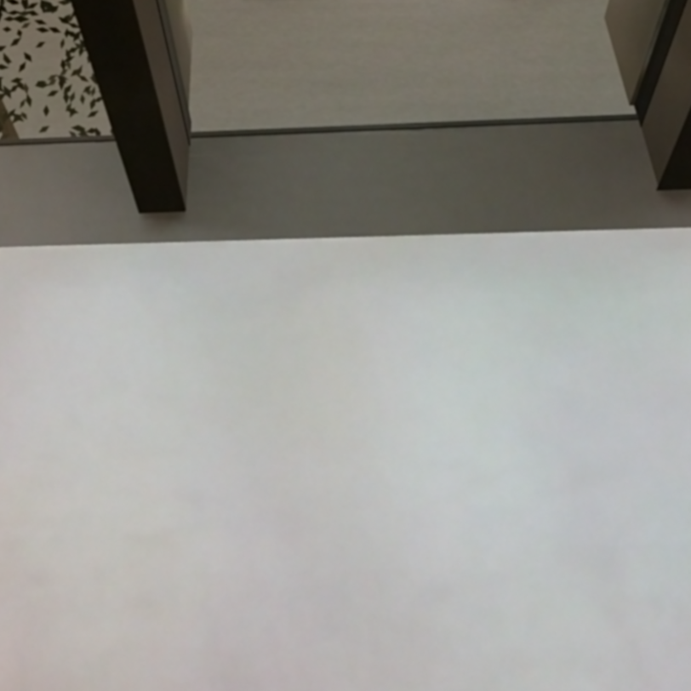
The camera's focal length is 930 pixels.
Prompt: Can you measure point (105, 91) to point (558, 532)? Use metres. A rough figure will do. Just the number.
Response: 0.92

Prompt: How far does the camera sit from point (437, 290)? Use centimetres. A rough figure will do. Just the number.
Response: 50

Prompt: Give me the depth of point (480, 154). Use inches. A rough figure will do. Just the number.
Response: 56

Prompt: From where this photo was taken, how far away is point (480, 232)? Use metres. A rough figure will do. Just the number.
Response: 1.33

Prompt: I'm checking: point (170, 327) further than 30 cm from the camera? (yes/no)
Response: yes

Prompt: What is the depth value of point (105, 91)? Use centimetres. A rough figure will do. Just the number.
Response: 116

